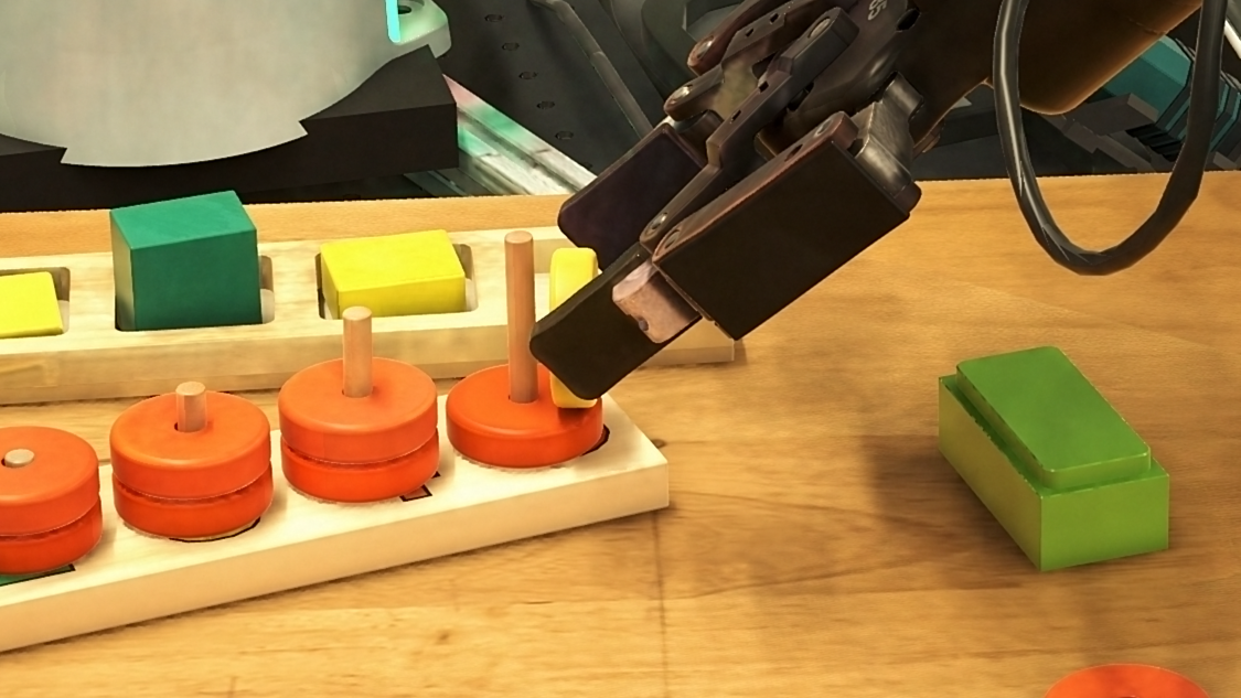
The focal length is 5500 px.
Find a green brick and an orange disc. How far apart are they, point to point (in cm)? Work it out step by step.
Green brick: at (1003, 407), depth: about 127.3 cm
Orange disc: at (152, 464), depth: about 124.4 cm
Difference in the image plane: about 19.5 cm
Depth difference = 127.3 - 124.4 = 2.9 cm
Total distance = sqrt(difference in the image plane^2 + depth difference^2) = sqrt(19.5^2 + 2.9^2) = 19.7 cm
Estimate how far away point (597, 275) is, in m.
1.285
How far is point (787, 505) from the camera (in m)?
1.285
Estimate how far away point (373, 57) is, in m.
1.712
